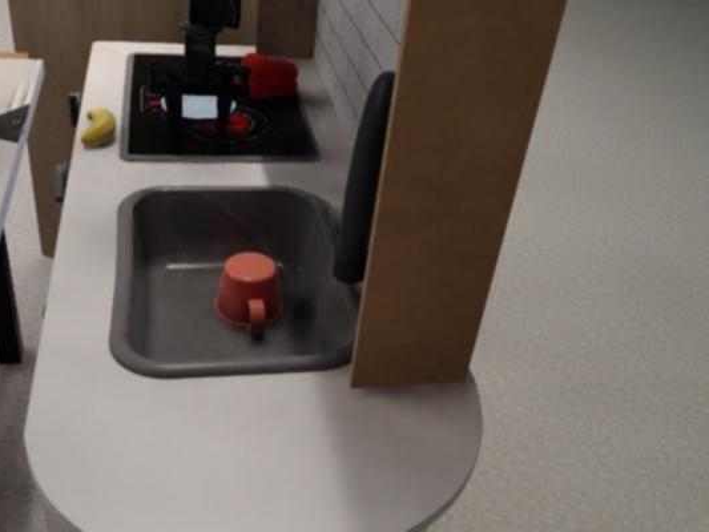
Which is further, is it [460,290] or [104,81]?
[104,81]

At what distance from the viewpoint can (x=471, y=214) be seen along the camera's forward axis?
453 millimetres

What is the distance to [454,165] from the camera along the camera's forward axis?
43.2 centimetres

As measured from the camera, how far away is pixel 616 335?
1.533 m

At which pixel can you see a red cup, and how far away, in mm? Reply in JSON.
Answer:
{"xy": [260, 298], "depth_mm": 642}

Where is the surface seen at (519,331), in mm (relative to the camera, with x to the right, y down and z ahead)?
(316, 126, 1507)

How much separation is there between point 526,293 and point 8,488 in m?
1.023

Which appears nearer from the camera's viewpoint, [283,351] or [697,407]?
[283,351]

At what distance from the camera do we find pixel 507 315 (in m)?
1.545

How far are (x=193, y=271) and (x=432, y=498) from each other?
343mm

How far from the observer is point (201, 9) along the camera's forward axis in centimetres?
70.8

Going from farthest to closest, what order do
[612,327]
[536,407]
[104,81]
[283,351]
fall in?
[612,327], [536,407], [104,81], [283,351]

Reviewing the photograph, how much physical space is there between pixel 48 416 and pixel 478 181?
0.947 feet

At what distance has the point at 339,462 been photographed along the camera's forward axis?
0.464 metres

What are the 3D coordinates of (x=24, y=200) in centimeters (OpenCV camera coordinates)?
(-71.6, -14.3, 168.4)

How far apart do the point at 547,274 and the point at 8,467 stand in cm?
110.6

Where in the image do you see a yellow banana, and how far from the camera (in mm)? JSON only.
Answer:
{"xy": [100, 128], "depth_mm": 743}

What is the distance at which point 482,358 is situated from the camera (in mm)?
1429

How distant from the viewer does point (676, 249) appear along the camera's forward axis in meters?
1.834
